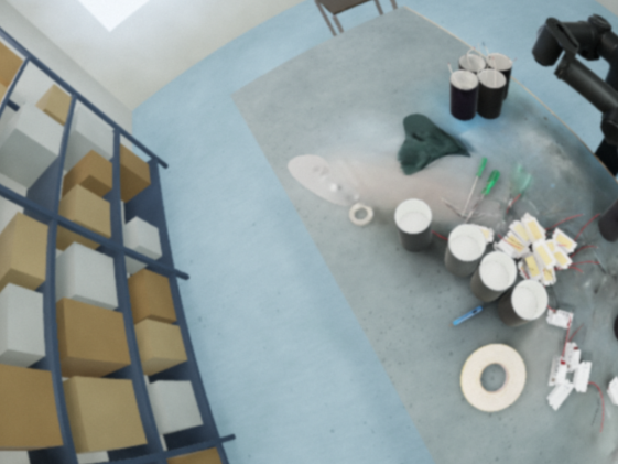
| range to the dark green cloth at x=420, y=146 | 1.104 metres. |
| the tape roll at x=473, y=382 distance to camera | 0.784 metres. |
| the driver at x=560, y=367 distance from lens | 0.701 metres. |
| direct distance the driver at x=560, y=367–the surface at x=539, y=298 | 0.229 metres. |
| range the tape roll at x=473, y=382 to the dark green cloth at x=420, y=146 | 0.791 metres. |
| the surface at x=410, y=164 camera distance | 1.109 metres. |
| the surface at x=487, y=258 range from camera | 0.809 metres. |
